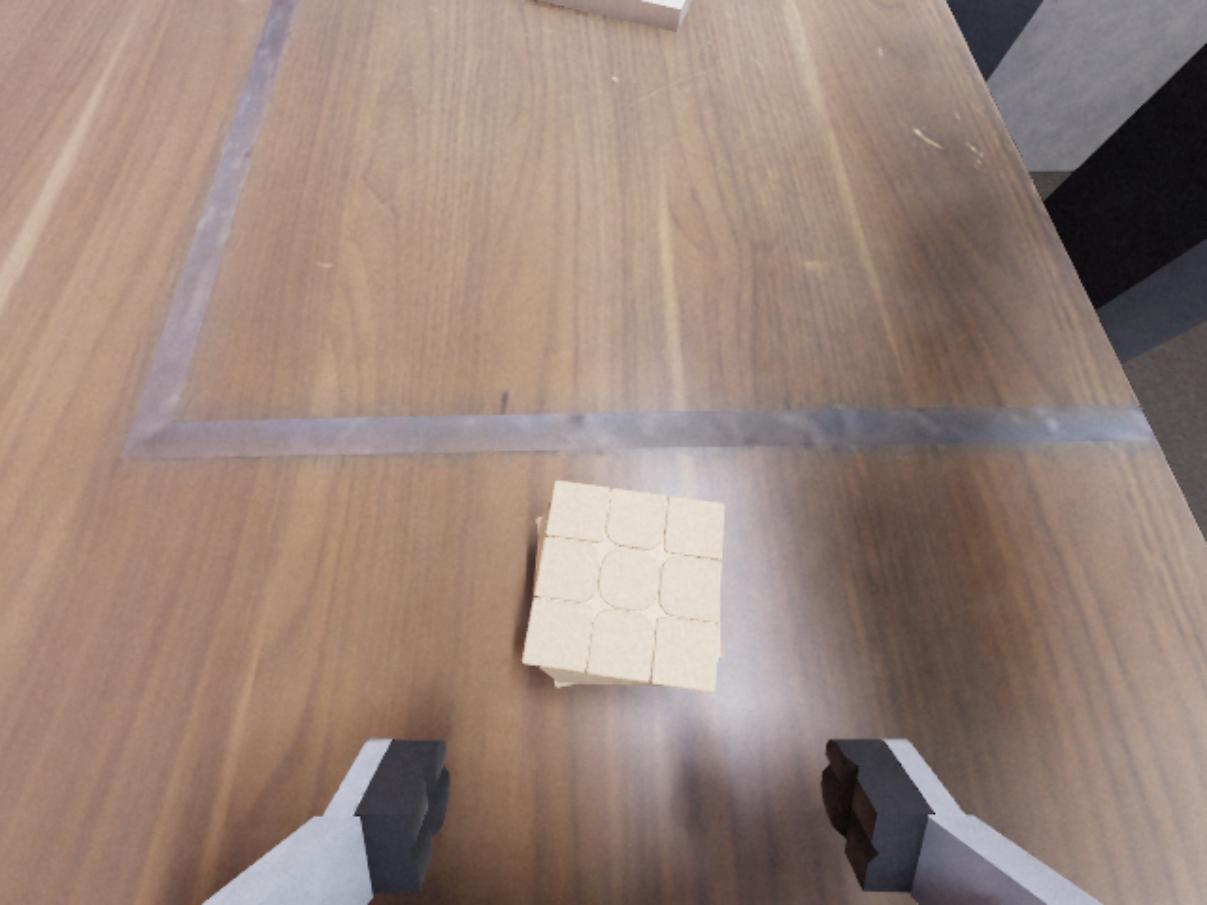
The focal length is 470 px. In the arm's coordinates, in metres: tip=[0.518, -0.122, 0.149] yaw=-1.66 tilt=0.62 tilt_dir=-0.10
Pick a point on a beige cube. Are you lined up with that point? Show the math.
Beige cube: at (653, 621)
Going straight down, the gripper lands at: (619, 701)
Error right in the picture ≈ 0.009 m
Error up in the picture ≈ 0.028 m
Picture right, in the arm's axes = (cos(yaw), sin(yaw)) = (cos(-1.66), sin(-1.66)) = (-0.089, -0.996)
Picture up, in the arm's axes = (-sin(yaw), cos(yaw)) = (0.996, -0.089)
Move = error right × picture right + error up × picture up = 0.009 × (-0.089, -0.996) + 0.028 × (0.996, -0.089) = (0.027, -0.011) m
Goal = tip + move = (0.518, -0.122) + (0.027, -0.011) = (0.545, -0.133) m
Length of the move = √(0.027² + (-0.011)²) = 0.029 m
Lined up (within 0.02 m)? 0.029 ≥ 0.02, so no
